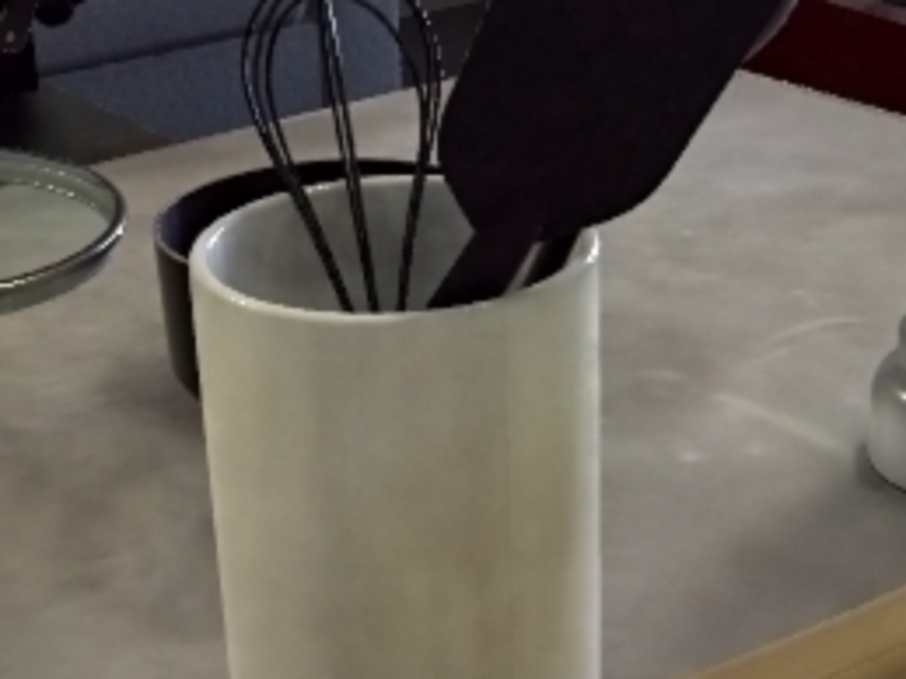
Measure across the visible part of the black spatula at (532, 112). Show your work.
Real size ≈ 6.3 cm
Edge pixels: (455, 79), (670, 171)
Size in pixels = √((670 − 455)² + (171 − 79)²) = 234 px
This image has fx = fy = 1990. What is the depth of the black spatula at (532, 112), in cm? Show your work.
Depth = focal length × real size / size in pixels = 1990 × 6.3 / 234 = 53.6 cm
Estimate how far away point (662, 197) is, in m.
1.146
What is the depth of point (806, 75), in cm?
257.9
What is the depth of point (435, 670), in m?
0.578
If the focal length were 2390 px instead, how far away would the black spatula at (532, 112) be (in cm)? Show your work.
Depth = focal length × real size / size in pixels = 2390 × 6.3 / 234 = 64.3 cm
